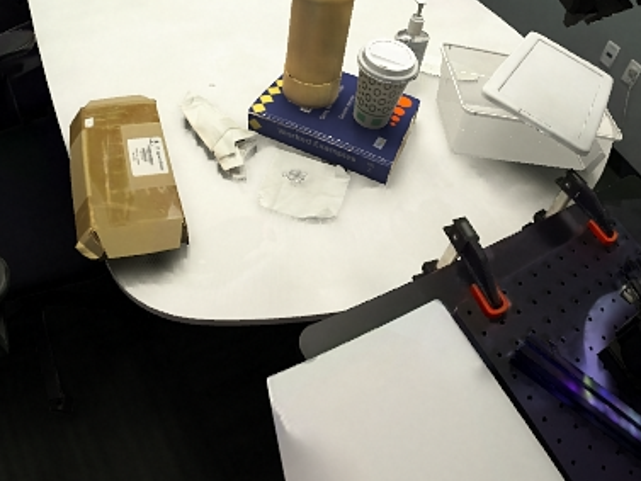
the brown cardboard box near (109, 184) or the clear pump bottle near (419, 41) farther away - the clear pump bottle
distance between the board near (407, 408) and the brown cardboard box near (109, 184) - 464 millimeters
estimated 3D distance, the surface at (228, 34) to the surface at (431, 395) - 830 millimeters
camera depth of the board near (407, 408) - 408 millimeters
